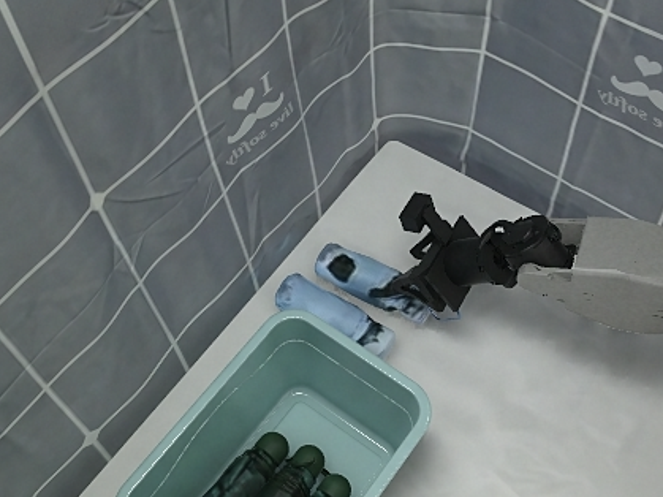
dist the spot at pixel <353, 235> to the light blue folded umbrella @ <352, 269> - 9.9 centimetres.
direct distance the spot at pixel <519, 314>–the spot at pixel <560, 423> - 16.3 centimetres.
direct distance the spot at pixel <299, 410>–the spot at pixel <121, 461> - 23.3 centimetres.
the spot at pixel <353, 235> depth estimate - 129.5 centimetres.
the light blue folded umbrella @ <352, 269> distance to camera - 120.9 centimetres.
the spot at pixel <347, 396> camera depth - 110.3 centimetres.
